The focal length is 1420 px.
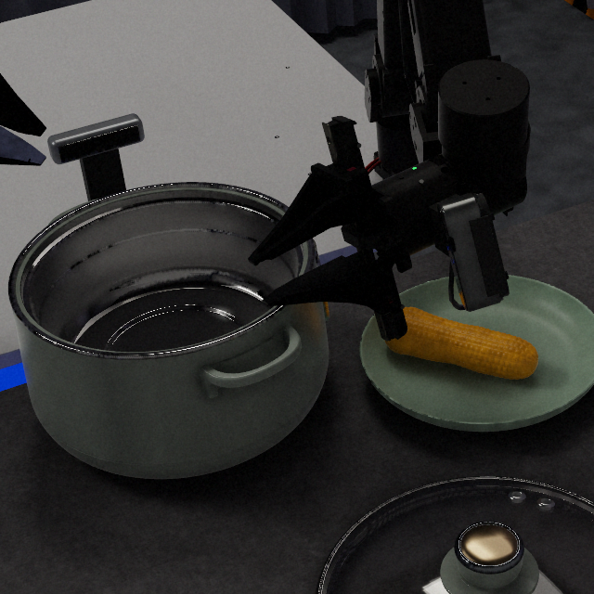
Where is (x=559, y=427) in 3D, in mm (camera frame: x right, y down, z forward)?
(204, 102, 1105)

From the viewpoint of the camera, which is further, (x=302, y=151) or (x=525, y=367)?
(x=302, y=151)

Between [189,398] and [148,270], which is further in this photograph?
[148,270]

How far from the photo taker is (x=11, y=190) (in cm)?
149.0

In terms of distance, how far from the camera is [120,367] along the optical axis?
100.9cm

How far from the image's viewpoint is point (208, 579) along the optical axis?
100.7cm

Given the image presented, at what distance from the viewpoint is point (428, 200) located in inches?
38.79

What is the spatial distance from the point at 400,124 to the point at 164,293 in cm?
31.9

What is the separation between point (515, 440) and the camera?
1.097 metres

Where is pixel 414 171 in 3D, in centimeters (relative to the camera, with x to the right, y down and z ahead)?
(8.3, -8.9, 100.0)

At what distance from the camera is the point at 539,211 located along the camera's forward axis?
275.3 centimetres

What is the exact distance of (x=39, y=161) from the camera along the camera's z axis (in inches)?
47.11

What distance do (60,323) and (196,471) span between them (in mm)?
187

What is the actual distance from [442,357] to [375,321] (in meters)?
0.071

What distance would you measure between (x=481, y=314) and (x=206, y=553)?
34.4 centimetres

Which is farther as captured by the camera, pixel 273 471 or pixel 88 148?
pixel 88 148

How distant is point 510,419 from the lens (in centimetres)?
110.9
